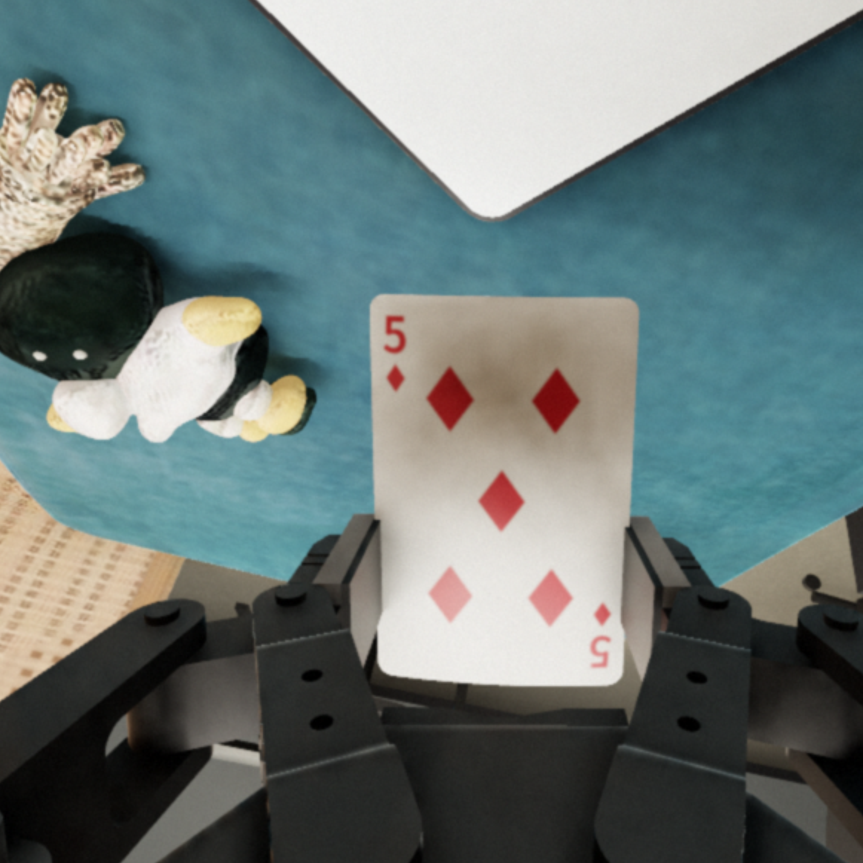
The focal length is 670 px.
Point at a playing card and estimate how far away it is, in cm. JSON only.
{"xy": [473, 562], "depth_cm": 14.4}
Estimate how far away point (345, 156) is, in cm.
29.5
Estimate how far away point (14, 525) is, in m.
0.778
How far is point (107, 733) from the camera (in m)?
0.084
